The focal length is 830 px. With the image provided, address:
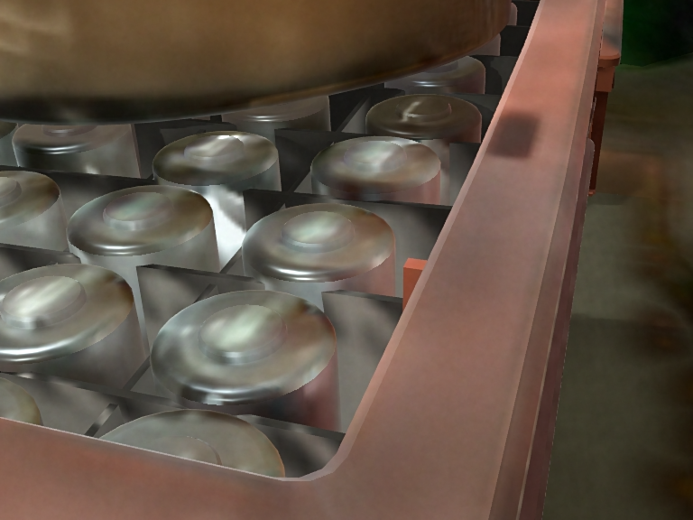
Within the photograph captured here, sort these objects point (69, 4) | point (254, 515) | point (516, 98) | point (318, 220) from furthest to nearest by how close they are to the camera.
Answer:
point (69, 4) > point (318, 220) > point (516, 98) > point (254, 515)

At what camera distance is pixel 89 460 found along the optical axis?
6.8cm

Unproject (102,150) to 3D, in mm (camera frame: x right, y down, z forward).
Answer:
(-68, -31, 233)

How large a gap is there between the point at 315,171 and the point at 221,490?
15.0 centimetres

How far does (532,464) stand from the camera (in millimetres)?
241

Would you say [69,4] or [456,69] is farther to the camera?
[456,69]

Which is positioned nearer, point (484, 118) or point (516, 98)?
point (516, 98)

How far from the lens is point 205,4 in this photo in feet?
0.691

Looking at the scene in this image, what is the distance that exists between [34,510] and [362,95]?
22.3 centimetres

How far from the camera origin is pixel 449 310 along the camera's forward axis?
0.283 feet

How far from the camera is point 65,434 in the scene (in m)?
0.071

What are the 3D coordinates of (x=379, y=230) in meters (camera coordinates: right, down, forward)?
(0.007, -0.006, 0.181)

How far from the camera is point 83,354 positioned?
0.151 m

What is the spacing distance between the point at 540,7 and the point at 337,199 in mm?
65

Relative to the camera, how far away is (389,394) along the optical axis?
0.075 m

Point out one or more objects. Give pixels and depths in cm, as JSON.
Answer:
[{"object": "metal cylinder", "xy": [399, 171], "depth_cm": 20.6}]

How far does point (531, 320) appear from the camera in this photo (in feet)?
0.276

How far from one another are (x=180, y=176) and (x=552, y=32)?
0.315 feet
